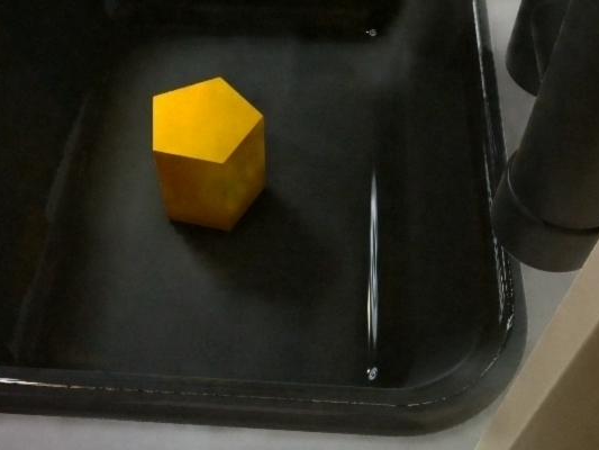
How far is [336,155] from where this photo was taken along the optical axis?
30.7cm

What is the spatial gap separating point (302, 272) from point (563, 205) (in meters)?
0.159

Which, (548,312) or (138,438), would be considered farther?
(548,312)

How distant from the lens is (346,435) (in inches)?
7.12

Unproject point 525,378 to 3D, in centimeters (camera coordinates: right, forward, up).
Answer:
(3.7, 12.9, -2.5)

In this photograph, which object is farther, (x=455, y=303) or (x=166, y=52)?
(x=166, y=52)

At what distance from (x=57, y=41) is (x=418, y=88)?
14.3 centimetres

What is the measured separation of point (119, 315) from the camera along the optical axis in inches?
10.45

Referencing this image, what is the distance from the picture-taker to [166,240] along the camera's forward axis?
0.930ft

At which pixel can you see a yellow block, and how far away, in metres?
[223, 165], 0.254 metres

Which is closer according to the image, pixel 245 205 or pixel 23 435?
pixel 23 435

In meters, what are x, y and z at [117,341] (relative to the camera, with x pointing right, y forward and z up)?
(-0.061, 0.260, -0.039)

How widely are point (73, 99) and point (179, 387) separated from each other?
0.561ft

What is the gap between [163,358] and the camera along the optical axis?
0.842 ft

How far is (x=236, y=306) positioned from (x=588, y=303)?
0.178 meters

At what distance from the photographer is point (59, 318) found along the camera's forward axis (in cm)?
26.4

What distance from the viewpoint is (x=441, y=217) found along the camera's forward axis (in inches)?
9.59

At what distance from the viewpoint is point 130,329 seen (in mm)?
263
